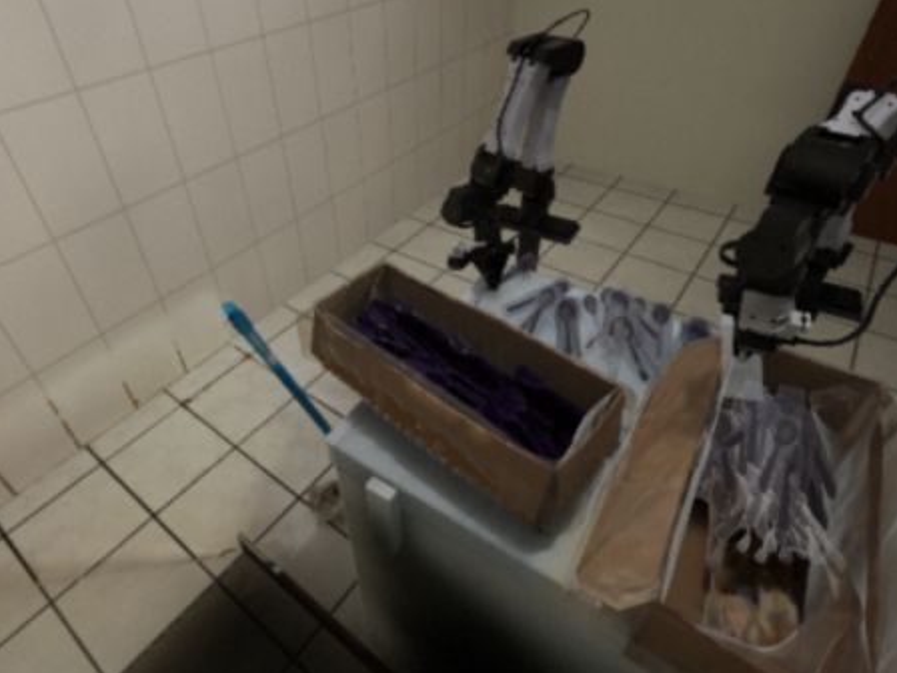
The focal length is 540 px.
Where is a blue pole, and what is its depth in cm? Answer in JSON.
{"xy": [259, 347], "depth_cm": 88.5}
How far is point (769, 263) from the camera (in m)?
0.572
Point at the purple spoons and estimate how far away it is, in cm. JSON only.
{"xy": [549, 413], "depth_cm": 86.8}
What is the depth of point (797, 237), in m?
0.561
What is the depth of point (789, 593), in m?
0.679
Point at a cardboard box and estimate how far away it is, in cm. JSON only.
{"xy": [569, 483], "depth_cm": 65.3}
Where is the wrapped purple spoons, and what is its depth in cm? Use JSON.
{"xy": [789, 505], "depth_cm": 68.8}
